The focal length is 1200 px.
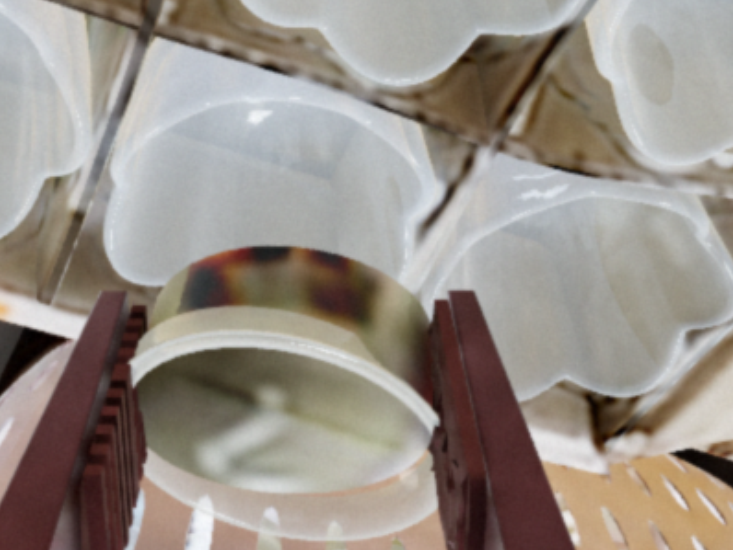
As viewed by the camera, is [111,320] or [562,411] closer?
[111,320]

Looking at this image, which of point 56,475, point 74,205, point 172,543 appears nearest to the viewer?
point 56,475

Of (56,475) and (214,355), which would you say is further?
(214,355)

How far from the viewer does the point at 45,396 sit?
0.258m

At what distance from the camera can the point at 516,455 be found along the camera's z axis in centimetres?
13.7

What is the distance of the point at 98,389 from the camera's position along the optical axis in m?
0.149

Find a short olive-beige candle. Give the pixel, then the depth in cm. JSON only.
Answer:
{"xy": [312, 328], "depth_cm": 15.5}

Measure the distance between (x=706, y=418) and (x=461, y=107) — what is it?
79 mm

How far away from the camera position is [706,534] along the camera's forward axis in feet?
0.956

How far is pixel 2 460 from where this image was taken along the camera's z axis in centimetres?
23.9

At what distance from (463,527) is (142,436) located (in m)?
0.052

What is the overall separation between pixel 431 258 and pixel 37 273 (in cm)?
6.8

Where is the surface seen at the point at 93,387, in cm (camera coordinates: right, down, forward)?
(-3.4, 1.4, 14.8)

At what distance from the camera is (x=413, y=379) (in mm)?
163

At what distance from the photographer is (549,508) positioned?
0.129 meters

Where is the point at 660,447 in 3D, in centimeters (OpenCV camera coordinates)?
(5.5, 3.2, 22.9)

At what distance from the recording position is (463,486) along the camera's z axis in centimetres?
13.6
